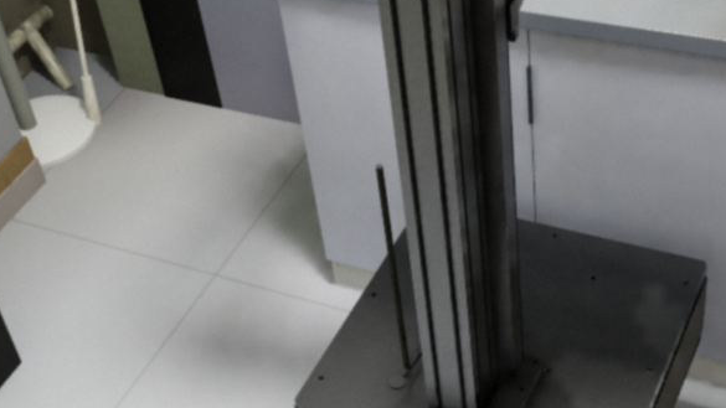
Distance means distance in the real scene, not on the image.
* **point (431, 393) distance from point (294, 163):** 1.3 metres.
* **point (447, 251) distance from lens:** 1.7 metres.
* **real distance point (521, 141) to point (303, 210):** 0.8 metres.
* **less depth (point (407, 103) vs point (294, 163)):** Point (407, 103).
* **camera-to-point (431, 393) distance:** 1.9 metres.
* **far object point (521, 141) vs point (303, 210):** Point (303, 210).
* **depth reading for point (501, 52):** 1.6 metres.
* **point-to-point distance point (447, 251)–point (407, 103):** 0.2 metres.
